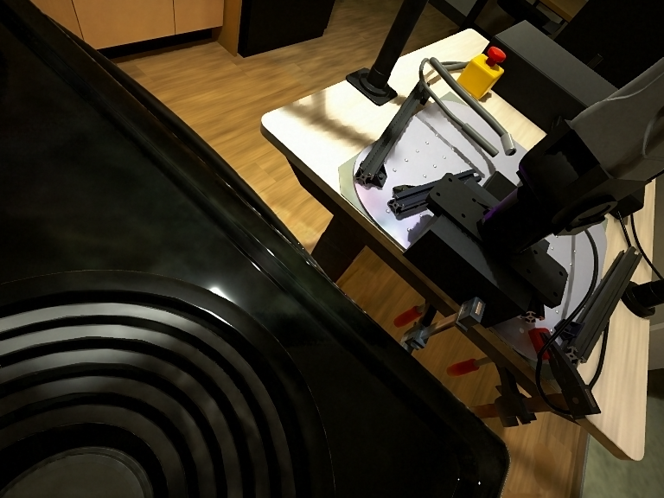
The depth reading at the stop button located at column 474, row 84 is 72.2 centimeters.
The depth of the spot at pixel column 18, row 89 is 21.7 centimeters.
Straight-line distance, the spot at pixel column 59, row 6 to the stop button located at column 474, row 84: 144.8 centimeters.
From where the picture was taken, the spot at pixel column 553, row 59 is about 79.3 centimeters away.
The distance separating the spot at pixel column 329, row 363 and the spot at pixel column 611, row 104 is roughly 28.9 centimeters.
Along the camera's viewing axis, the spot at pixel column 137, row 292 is 17.5 centimeters out.
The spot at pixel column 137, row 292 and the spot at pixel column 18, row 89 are 17.7 centimeters apart.
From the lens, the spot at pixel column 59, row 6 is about 112.9 centimeters away.
